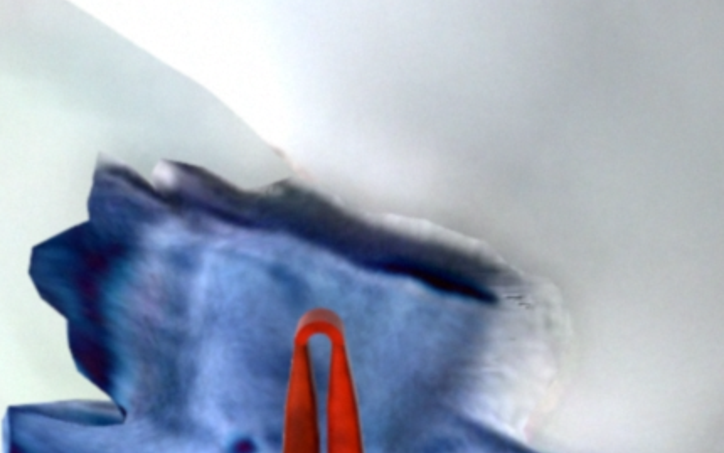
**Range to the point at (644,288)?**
9.0 inches

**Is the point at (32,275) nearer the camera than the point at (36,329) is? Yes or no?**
yes

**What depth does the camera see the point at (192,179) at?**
7.2 inches

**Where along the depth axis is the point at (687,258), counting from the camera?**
8.9 inches

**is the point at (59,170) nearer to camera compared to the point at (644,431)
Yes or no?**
yes

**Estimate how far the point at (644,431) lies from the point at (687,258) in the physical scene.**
2.7 inches

